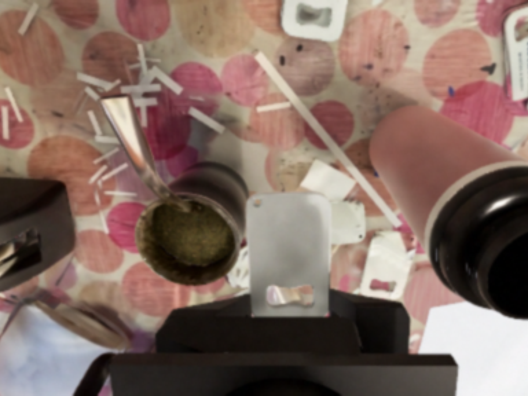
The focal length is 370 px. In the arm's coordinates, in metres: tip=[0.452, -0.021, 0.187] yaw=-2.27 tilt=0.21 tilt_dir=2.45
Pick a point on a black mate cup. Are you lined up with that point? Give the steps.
Black mate cup: at (194, 184)
Spot straight below the gripper: (292, 191)
Gap right in the picture ≈ -0.073 m
Gap up in the picture ≈ 0.038 m
Picture right, in the arm's axes = (cos(yaw), sin(yaw)) = (cos(-2.27), sin(-2.27)) = (-0.644, -0.765)
Picture up, in the arm's axes = (-sin(yaw), cos(yaw)) = (0.765, -0.644)
Move = gap right × picture right + gap up × picture up = -0.073 × (-0.644, -0.765) + 0.038 × (0.765, -0.644) = (0.076, 0.031) m
New position = tip + move = (0.452, -0.021) + (0.076, 0.031) = (0.528, 0.010) m
Distance to move = √(0.076² + 0.031²) = 0.082 m
Lined up (within 0.02 m)? 0.082 ≥ 0.02, so no
